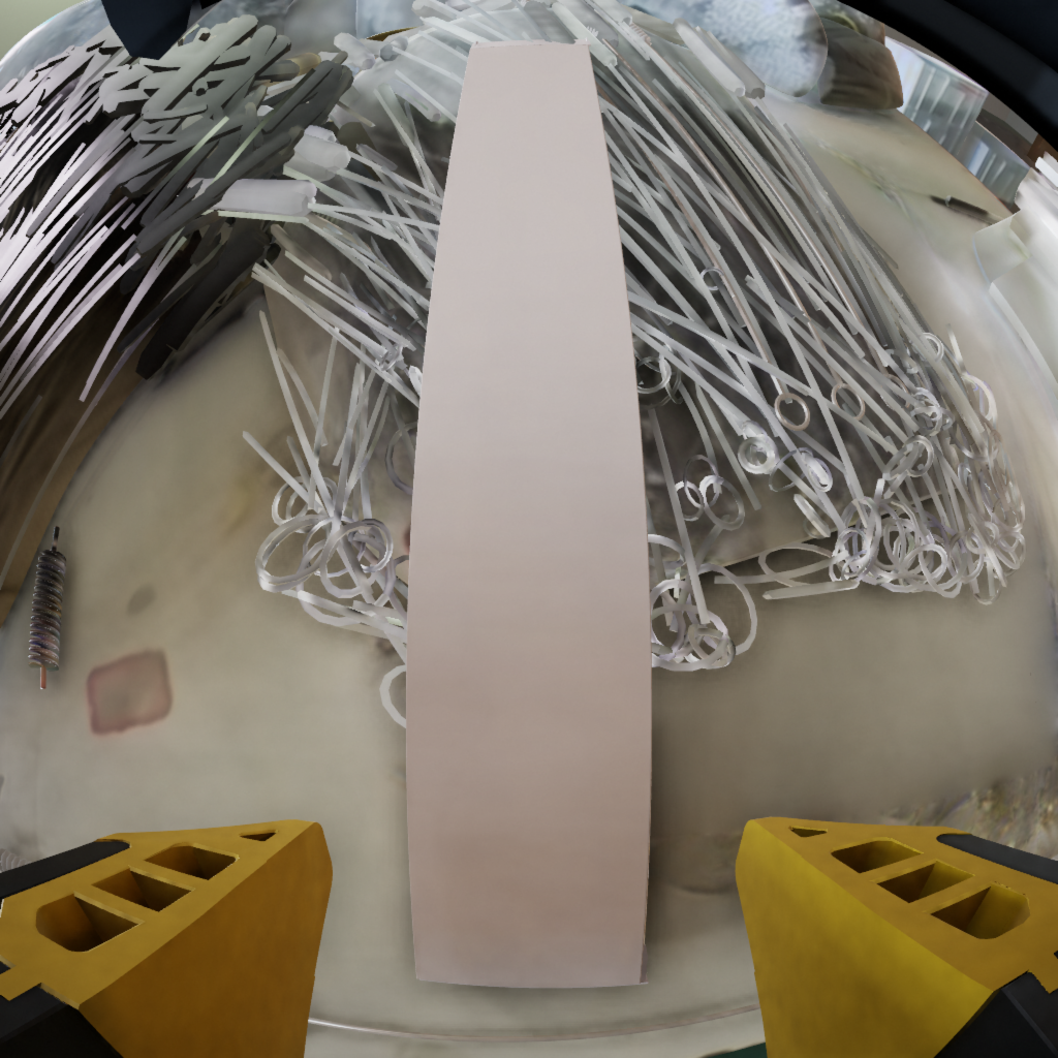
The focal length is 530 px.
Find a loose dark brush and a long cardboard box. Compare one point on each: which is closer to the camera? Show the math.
Loose dark brush: pixel (57, 562), depth ≈ 13.5 cm
Long cardboard box: pixel (565, 750), depth ≈ 9.9 cm
Comparison: 9.9 < 13.5
Answer: long cardboard box
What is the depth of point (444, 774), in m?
0.099
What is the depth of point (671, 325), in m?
0.149
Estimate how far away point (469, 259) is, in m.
0.127
